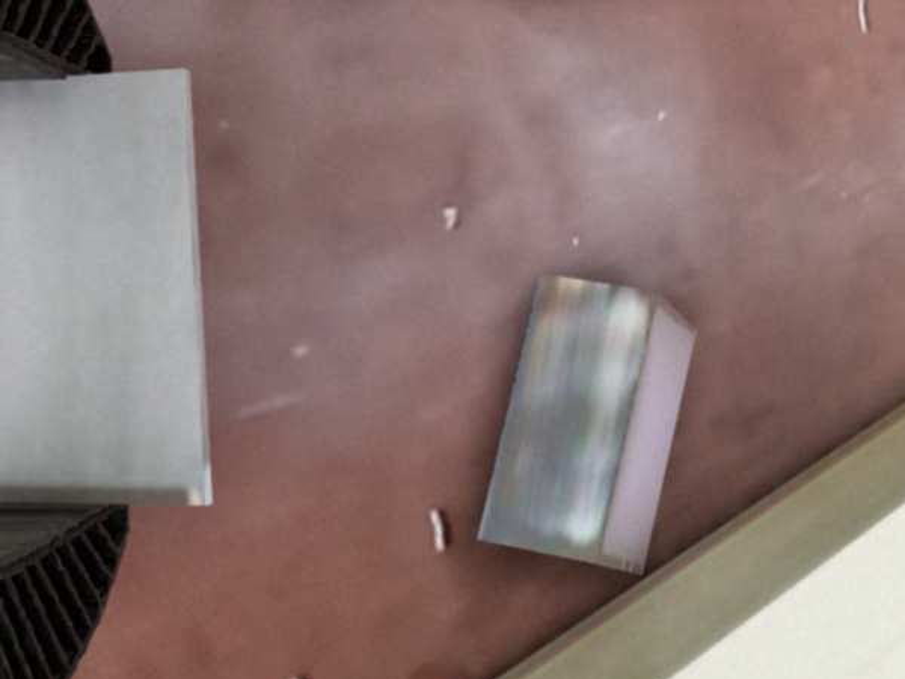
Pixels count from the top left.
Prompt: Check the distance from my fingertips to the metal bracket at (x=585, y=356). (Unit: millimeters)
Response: 106 mm

